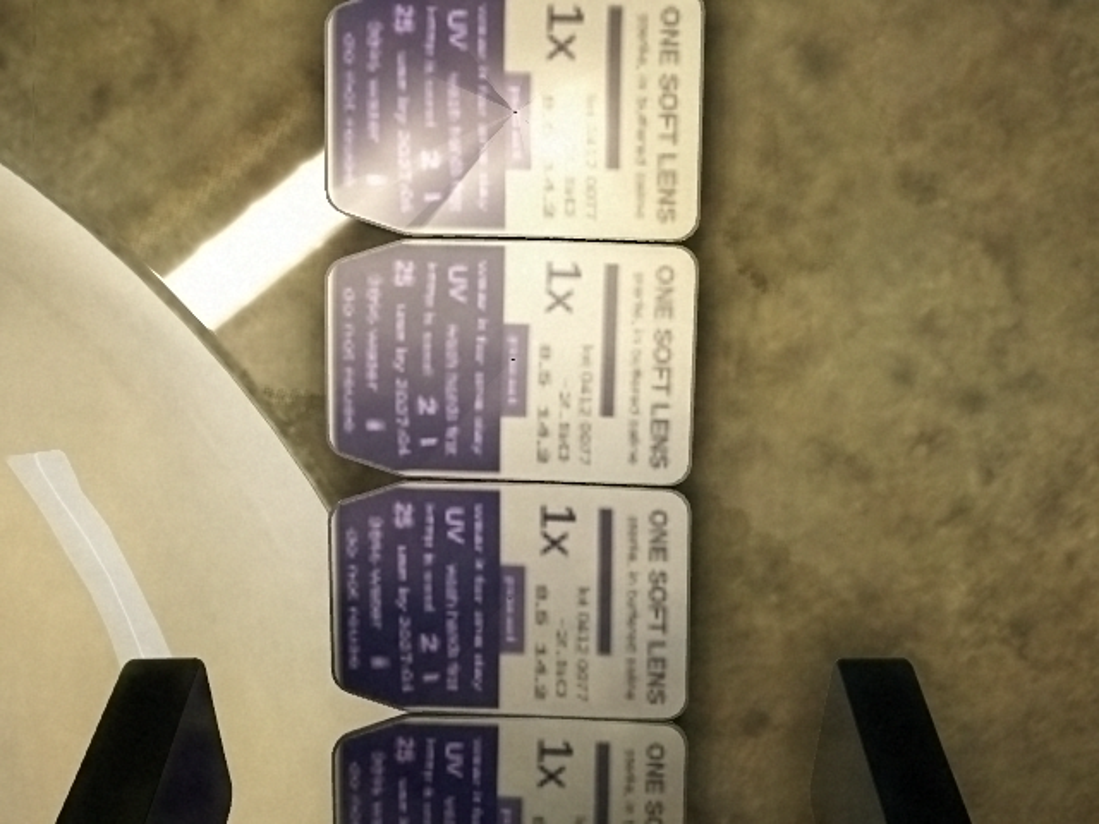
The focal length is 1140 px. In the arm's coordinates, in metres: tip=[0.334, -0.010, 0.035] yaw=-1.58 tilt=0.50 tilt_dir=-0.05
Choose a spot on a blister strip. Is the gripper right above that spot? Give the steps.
Blister strip: at (418, 565)
Going straight down, the gripper lands at: (518, 628)
Offset right in the image ~ -0.012 m
Offset up in the image ~ 0.008 m
Image right, in the arm's axes = (cos(yaw), sin(yaw)) = (cos(-1.58), sin(-1.58)) = (-0.009, -1.000)
Image up, in the arm's axes = (-sin(yaw), cos(yaw)) = (1.000, -0.009)
Move = offset right * image right + offset up * image up = -0.012 * (-0.009, -1.000) + 0.008 * (1.000, -0.009) = (0.008, 0.012) m
Target = tip + move = (0.334, -0.010) + (0.008, 0.012) = (0.342, 0.002) m
Distance to move = sqrt(0.008**2 + 0.012**2) = 0.014 m
Lined up (within 0.02 m)? 0.014 < 0.02, so yes
